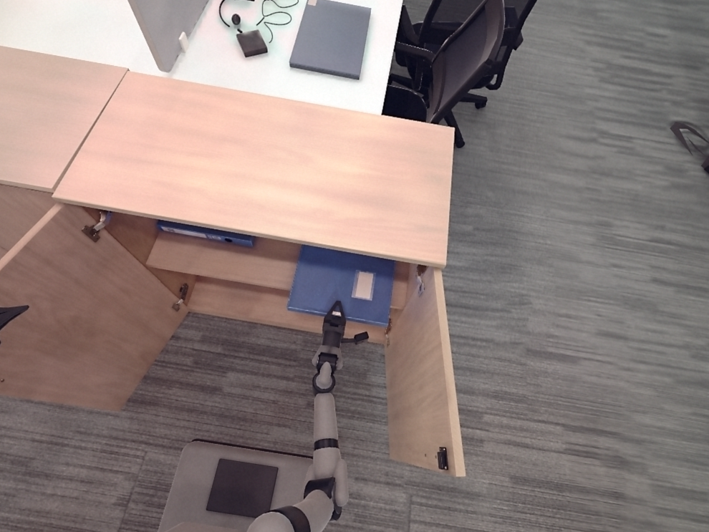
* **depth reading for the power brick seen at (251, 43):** 128.8 cm
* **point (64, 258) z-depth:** 92.8 cm
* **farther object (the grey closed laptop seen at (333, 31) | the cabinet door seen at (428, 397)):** the grey closed laptop
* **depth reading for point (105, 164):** 89.6 cm
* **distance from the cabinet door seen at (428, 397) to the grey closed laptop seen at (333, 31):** 124.5 cm
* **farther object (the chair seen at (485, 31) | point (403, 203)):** the chair seen at (485, 31)
